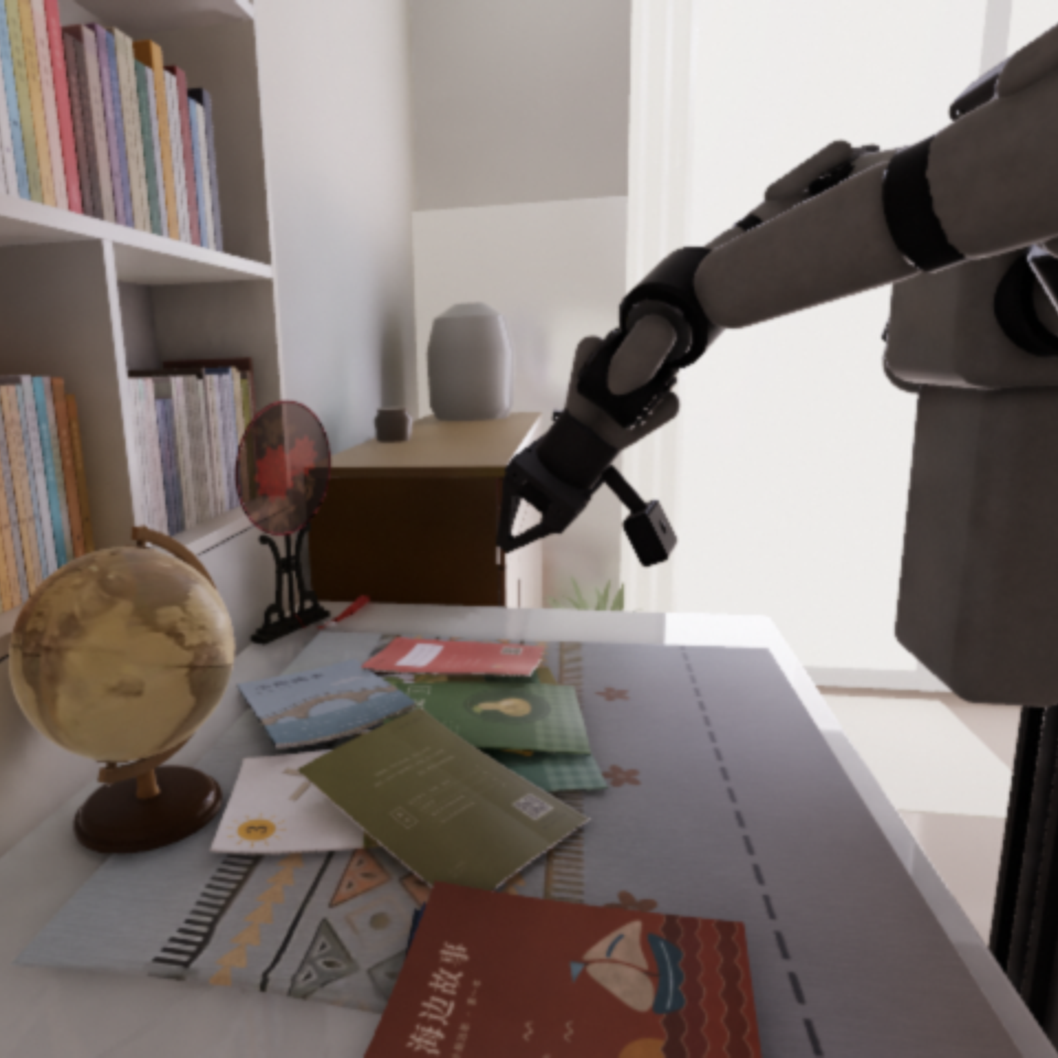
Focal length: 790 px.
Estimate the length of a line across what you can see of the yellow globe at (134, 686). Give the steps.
True size ≈ 27.4 cm
Opposite edges: (80, 558), (196, 830)
Size in the image = √((196 - 80)² + (830 - 558)²) = 296 px
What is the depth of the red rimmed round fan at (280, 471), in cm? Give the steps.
True size ≈ 20.8 cm
Opposite edges: (254, 524), (311, 410)
Size in the image = √((311 - 254)² + (524 - 410)²) = 127 px
Depth = focal length · true size / size in the image = 790 · 20.8 / 127 = 129.4 cm
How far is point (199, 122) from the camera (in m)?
1.107
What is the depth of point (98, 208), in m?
0.878
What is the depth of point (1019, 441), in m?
0.643
